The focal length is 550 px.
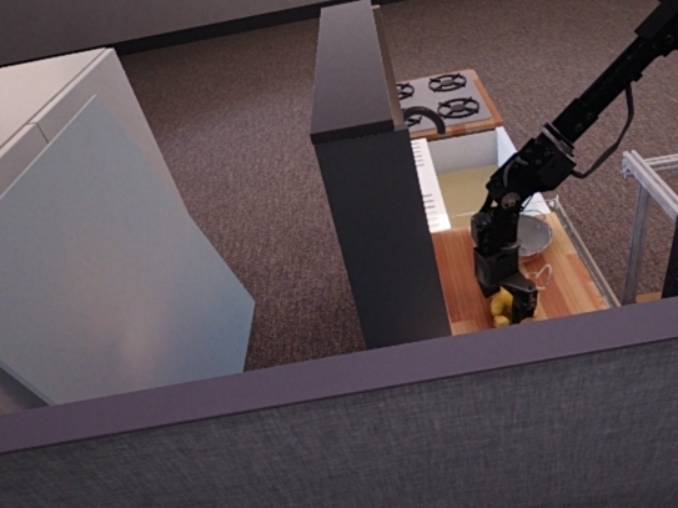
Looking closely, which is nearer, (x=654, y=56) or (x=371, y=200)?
(x=371, y=200)

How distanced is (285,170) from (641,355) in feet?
6.551

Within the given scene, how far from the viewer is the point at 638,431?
0.402 meters

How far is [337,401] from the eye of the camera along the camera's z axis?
1.168ft

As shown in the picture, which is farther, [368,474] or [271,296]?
[271,296]

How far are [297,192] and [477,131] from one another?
3.528 feet

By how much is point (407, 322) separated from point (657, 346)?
21.4 centimetres

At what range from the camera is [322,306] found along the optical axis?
5.135 feet

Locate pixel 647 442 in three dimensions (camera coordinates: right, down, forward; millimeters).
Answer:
(239, 146, 414)

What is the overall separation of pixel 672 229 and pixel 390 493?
4.669 ft

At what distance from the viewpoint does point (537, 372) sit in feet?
1.136

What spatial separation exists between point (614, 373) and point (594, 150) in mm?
1773

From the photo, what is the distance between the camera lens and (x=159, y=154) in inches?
62.49

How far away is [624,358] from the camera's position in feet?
1.120

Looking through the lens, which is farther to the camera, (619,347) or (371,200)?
(371,200)

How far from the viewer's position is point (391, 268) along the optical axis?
0.459 meters

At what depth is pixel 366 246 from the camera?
0.444 metres

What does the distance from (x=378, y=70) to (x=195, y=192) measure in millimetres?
1904

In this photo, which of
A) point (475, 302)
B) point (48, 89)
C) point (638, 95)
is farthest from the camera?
point (638, 95)

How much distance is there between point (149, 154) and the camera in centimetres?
152.3

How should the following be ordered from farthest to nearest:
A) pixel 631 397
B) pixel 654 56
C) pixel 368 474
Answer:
1. pixel 654 56
2. pixel 368 474
3. pixel 631 397

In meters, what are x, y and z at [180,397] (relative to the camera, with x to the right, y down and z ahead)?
(-0.104, 0.095, 0.371)

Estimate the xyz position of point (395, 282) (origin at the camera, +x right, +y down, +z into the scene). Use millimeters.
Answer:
(49, 24, 468)
